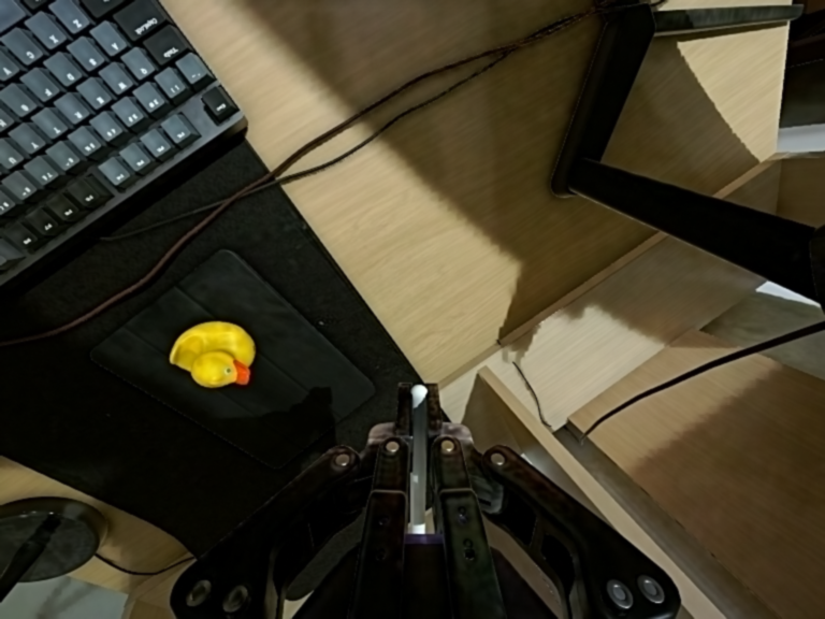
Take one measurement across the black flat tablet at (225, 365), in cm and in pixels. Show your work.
Actual size ≈ 25.0 cm
Edges: (156, 299), (309, 444)
Size in pixels = √((309 - 156)² + (444 - 299)²) = 211 px
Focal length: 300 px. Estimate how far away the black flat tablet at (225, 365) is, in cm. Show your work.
Depth = focal length × actual size / size in pixels = 300 × 25.0 / 211 = 35.5 cm
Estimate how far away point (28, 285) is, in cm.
27.6
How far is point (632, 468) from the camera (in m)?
0.469
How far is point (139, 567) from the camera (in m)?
0.436
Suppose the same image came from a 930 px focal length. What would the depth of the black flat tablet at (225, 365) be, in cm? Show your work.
Depth = focal length × actual size / size in pixels = 930 × 25.0 / 211 = 110.2 cm
